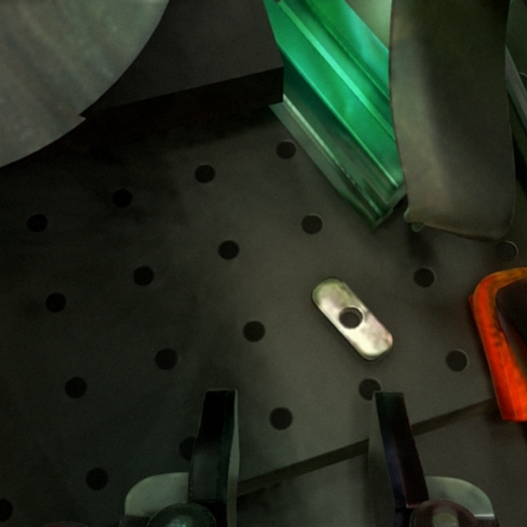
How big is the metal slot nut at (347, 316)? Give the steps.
True size ≈ 2.7 cm
Edge pixels: (318, 284), (383, 356)
Apparent size = √((383 − 318)² + (356 − 284)²) = 97 px
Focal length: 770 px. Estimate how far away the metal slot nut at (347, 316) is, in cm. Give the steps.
Depth = focal length × true size ÷ apparent size = 770 × 2.7 ÷ 97 = 21.4 cm
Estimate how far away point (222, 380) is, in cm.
21.4
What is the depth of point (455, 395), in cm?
21.2
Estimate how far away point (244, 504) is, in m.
0.216
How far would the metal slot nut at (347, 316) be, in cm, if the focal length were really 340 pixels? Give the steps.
Depth = focal length × true size ÷ apparent size = 340 × 2.7 ÷ 97 = 9.5 cm
